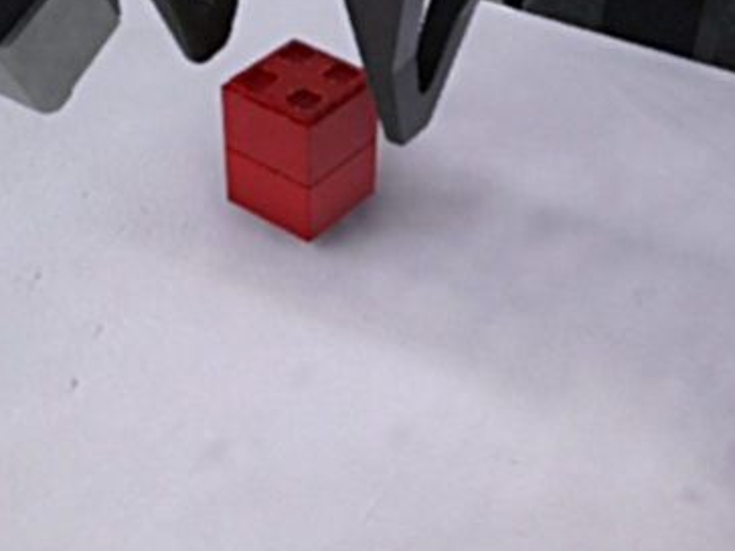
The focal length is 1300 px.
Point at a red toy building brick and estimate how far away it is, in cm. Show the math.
Location: (308, 134)
Opposite edges: (259, 59), (337, 166)
Span in pixels = √((337 − 259)² + (166 − 59)²) = 132 px
Actual span ≈ 3.6 cm
Distance from the camera = focal length × actual span / span in pixels = 1300 × 3.6 / 132 = 35.5 cm
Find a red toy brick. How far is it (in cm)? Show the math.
Location: (260, 179)
Opposite edges: (226, 196), (376, 188)
Span in pixels = √((376 − 226)² + (196 − 188)²) = 150 px
Actual span ≈ 4.3 cm
Distance from the camera = focal length × actual span / span in pixels = 1300 × 4.3 / 150 = 37.3 cm
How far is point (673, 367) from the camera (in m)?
0.33
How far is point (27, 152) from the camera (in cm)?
38.7
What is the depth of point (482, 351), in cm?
33.2
